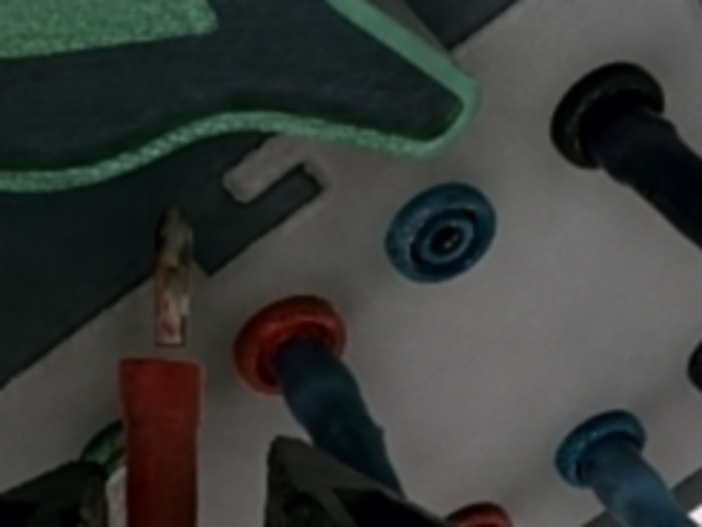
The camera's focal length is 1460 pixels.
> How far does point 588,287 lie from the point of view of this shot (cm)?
19.2
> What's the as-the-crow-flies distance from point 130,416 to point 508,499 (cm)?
8.2
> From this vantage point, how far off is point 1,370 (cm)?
15.9
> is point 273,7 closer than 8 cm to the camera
no
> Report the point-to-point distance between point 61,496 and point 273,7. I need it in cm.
4.8
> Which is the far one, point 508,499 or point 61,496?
point 508,499
